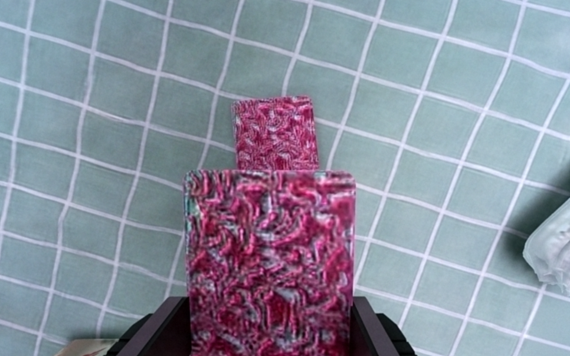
> how far between the pink mottled card at pixel 248,257 and the point at 51,261
0.208 m
> please estimate depth for the point at 48,340
0.178 m
> Based on this photo, what's the distance between the point at 377,268 and the point at 21,307?
0.291 m
> how far away is the pink mottled card at pixel 248,257 from the camera in this shot
0.072 m
> Distance of the point at 309,180 from the lens?
0.067 m
> the depth at the point at 534,89?
0.148 m
